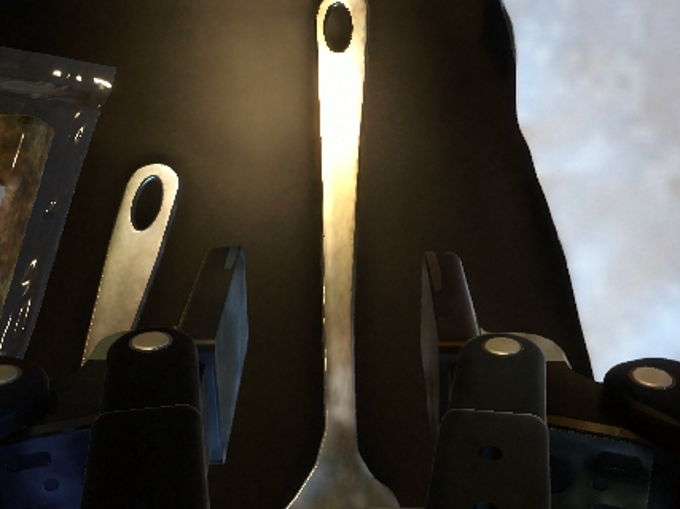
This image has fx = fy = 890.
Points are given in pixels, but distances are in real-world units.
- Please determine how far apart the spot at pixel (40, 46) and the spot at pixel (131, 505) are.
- They're about 0.267 m apart.
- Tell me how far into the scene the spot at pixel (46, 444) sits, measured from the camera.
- The spot at pixel (46, 444) sits about 0.113 m away.
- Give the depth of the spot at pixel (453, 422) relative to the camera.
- I'd estimate 0.097 m.
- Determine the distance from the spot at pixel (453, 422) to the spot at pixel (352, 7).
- That's roughly 0.237 m.
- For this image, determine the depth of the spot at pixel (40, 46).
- About 0.317 m.
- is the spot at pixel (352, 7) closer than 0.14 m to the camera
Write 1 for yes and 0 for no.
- 0
